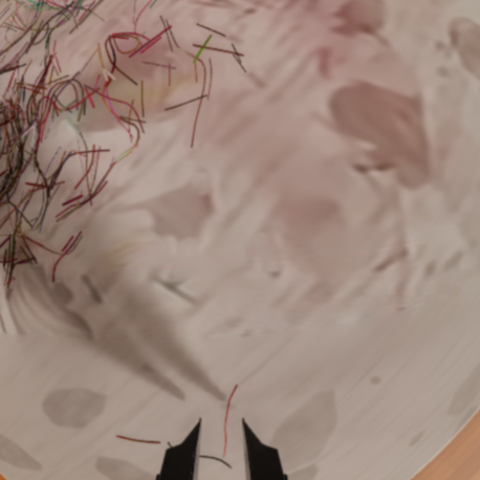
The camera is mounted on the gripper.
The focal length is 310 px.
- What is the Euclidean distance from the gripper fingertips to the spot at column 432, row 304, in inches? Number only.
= 5.1
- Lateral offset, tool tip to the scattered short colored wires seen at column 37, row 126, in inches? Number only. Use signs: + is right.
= -3.9
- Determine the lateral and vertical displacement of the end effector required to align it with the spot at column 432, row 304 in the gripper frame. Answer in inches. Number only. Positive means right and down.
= (4.6, -2.1)
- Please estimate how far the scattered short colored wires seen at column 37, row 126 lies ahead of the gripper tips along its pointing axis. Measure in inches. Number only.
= 0.3
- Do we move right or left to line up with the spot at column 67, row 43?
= left
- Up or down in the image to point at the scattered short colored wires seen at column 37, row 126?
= up
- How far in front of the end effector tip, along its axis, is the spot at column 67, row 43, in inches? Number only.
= 0.4
